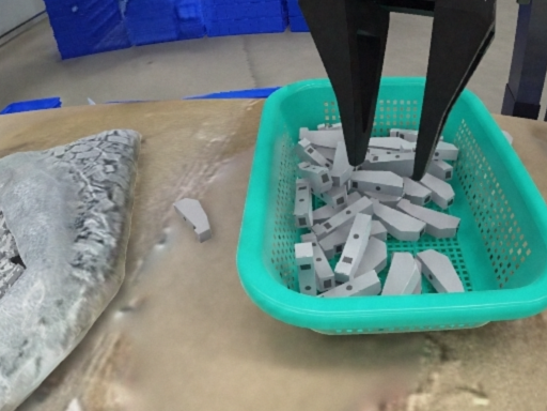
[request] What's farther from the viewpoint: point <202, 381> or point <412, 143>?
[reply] Point <412, 143>
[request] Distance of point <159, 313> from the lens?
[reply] 234 mm
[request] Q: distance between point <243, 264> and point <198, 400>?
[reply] 74 mm
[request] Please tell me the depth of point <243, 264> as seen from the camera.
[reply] 181 mm
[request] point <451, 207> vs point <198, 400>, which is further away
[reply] Point <451, 207>
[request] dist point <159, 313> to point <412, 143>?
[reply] 205 mm
